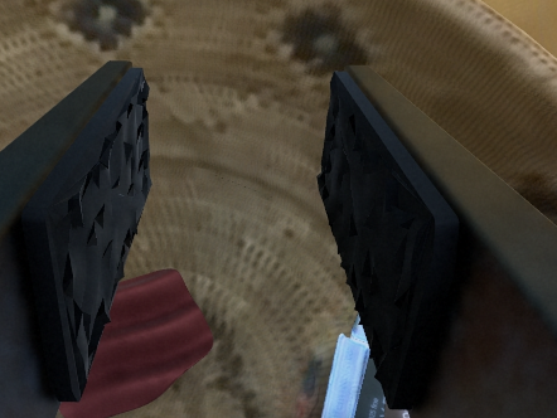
How much approach distance remains between the fingertips and the spot at (216, 333)? Tell me briefly.
About 38mm.
How much approach distance remains between the fingertips and the spot at (20, 129)? Tell me briefly.
About 86mm.
The spot at (216, 333) is the target. How far do I shift sideways and vertically to align? Tell me briefly.
6mm to the left and 79mm down should do it.
How far left or right of the fingertips is the spot at (20, 129)? Tell me briefly.
Probably 75mm to the left.
